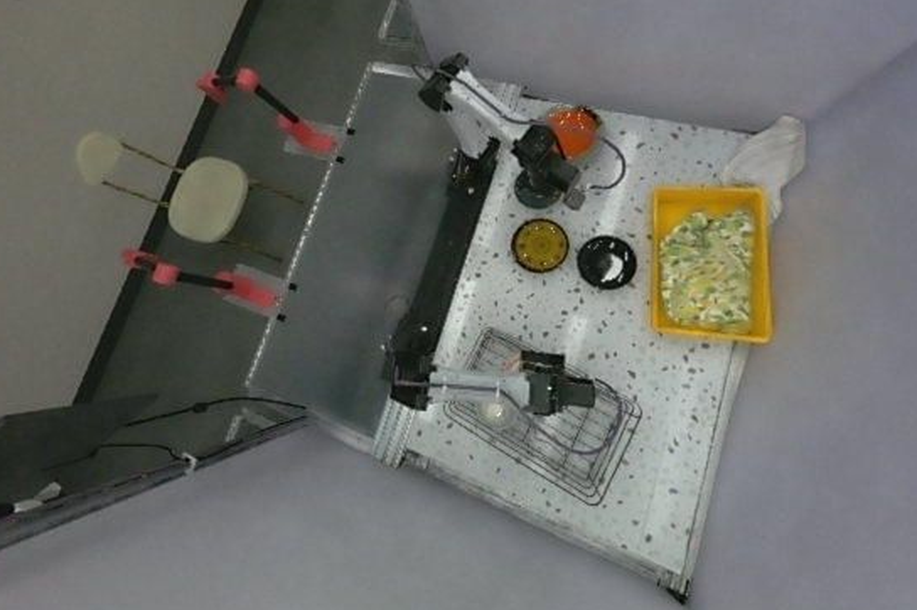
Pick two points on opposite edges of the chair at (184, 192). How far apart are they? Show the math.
Real span ≈ 34.7 cm
Opposite edges: (175, 230), (192, 163)
Span in pixels = √((192 − 175)² + (230 − 163)²) = 69 px
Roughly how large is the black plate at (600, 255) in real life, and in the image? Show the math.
Real span ≈ 14.9 cm
Opposite edges: (606, 234), (606, 289)
Span in pixels = 289 − 234 = 55 px
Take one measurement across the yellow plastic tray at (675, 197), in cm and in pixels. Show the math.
Real span ≈ 37.5 cm
Opposite edges: (711, 187), (711, 338)
Span in pixels = 338 − 187 = 151 px
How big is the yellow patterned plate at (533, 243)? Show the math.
Real span ≈ 14.9 cm
Opposite edges: (514, 245), (569, 245)
Span in pixels = 569 − 514 = 55 px
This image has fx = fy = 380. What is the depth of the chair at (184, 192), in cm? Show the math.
Distance = focal length × real span / span in pixels = 380 × 34.7 / 69 = 191.1 cm
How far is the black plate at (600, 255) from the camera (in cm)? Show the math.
Distance = focal length × real span / span in pixels = 380 × 14.9 / 55 = 102.9 cm
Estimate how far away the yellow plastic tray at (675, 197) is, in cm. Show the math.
Distance = focal length × real span / span in pixels = 380 × 37.5 / 151 = 94.4 cm
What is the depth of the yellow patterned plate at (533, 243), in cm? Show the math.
Distance = focal length × real span / span in pixels = 380 × 14.9 / 55 = 102.9 cm
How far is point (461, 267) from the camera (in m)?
1.14
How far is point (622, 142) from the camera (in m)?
1.11
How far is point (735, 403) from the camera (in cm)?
91.9
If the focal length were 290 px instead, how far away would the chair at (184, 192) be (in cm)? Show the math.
Distance = focal length × real span / span in pixels = 290 × 34.7 / 69 = 145.8 cm
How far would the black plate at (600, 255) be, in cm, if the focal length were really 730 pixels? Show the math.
Distance = focal length × real span / span in pixels = 730 × 14.9 / 55 = 197.8 cm
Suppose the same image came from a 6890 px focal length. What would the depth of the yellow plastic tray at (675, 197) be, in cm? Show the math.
Distance = focal length × real span / span in pixels = 6890 × 37.5 / 151 = 1711.1 cm
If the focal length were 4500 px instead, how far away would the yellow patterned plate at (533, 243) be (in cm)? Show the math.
Distance = focal length × real span / span in pixels = 4500 × 14.9 / 55 = 1219.1 cm
